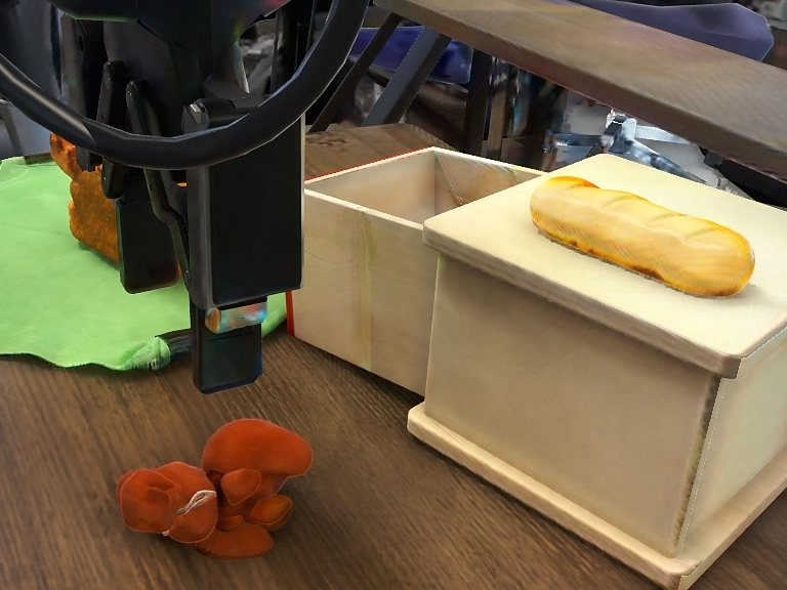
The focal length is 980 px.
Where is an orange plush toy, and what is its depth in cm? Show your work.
Location: (236, 462)
Edge pixels: (189, 542), (233, 420)
Size in the image = √((233 − 189)² + (542 − 420)²) = 130 px
Physical size ≈ 5.2 cm
Depth = focal length × physical size ÷ size in the image = 980 × 5.2 ÷ 130 = 39.2 cm
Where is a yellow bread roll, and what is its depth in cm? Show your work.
Location: (598, 217)
Edge pixels: (530, 197), (752, 275)
Size in the image = √((752 − 530)² + (275 − 197)²) = 235 px
Physical size ≈ 9.7 cm
Depth = focal length × physical size ÷ size in the image = 980 × 9.7 ÷ 235 = 40.5 cm
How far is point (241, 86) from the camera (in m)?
0.286
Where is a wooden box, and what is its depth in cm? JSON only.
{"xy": [602, 455], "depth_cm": 40.0}
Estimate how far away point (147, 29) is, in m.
0.282
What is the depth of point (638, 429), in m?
0.383
